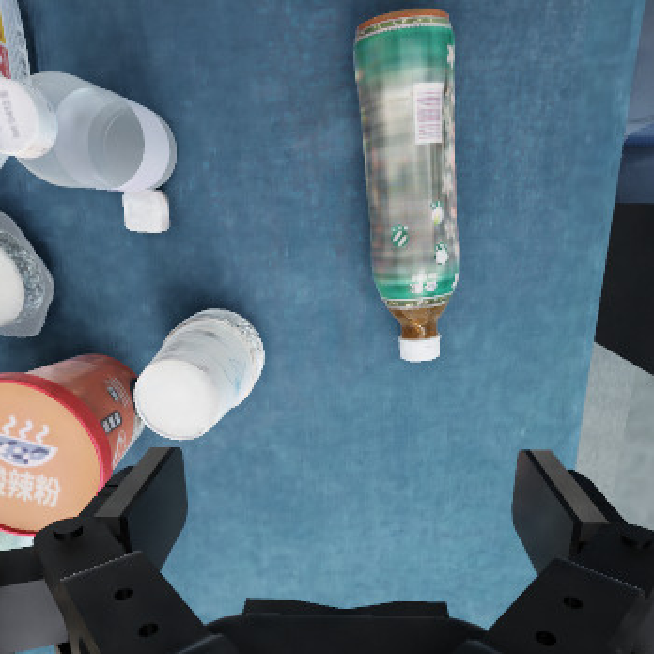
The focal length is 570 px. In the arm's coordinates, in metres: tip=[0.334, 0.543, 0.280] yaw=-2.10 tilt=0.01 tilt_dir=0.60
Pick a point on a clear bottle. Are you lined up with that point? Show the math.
Clear bottle: at (132, 151)
Going straight down, the gripper lands at: (353, 294)
Offset right in the image ~ -0.130 m
Offset up in the image ~ 0.098 m
Image right, in the arm's axes = (cos(yaw), sin(yaw)) = (cos(-2.10), sin(-2.10)) = (-0.505, -0.863)
Image up, in the arm's axes = (-sin(yaw), cos(yaw)) = (0.863, -0.505)
Move = offset right * image right + offset up * image up = -0.130 * (-0.505, -0.863) + 0.098 * (0.863, -0.505) = (0.150, 0.063) m
Goal = tip + move = (0.334, 0.543) + (0.150, 0.063) = (0.484, 0.606) m
Length of the move = sqrt(0.150**2 + 0.063**2) = 0.163 m
Lined up (within 0.02 m)? 0.163 >= 0.02, so no
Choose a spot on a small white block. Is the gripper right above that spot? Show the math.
Small white block: at (151, 205)
Going straight down, the gripper lands at: (353, 294)
Offset right in the image ~ -0.145 m
Offset up in the image ~ 0.067 m
Image right, in the arm's axes = (cos(yaw), sin(yaw)) = (cos(-2.10), sin(-2.10)) = (-0.505, -0.863)
Image up, in the arm's axes = (-sin(yaw), cos(yaw)) = (0.863, -0.505)
Move = offset right * image right + offset up * image up = -0.145 * (-0.505, -0.863) + 0.067 * (0.863, -0.505) = (0.131, 0.091) m
Goal = tip + move = (0.334, 0.543) + (0.131, 0.091) = (0.465, 0.634) m
Length of the move = sqrt(0.131**2 + 0.091**2) = 0.160 m
Lined up (within 0.02 m)? 0.160 >= 0.02, so no
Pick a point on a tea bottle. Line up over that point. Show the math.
Tea bottle: at (404, 194)
Going straight down, the gripper lands at: (353, 294)
Offset right in the image ~ 0.034 m
Offset up in the image ~ 0.073 m
Image right, in the arm's axes = (cos(yaw), sin(yaw)) = (cos(-2.10), sin(-2.10)) = (-0.505, -0.863)
Image up, in the arm's axes = (-sin(yaw), cos(yaw)) = (0.863, -0.505)
Move = offset right * image right + offset up * image up = 0.034 * (-0.505, -0.863) + 0.073 * (0.863, -0.505) = (0.046, -0.066) m
Goal = tip + move = (0.334, 0.543) + (0.046, -0.066) = (0.380, 0.477) m
Length of the move = sqrt(0.046**2 + (-0.066)**2) = 0.080 m
Lined up before the move (within 0.02 m)? 0.080 >= 0.02, so no
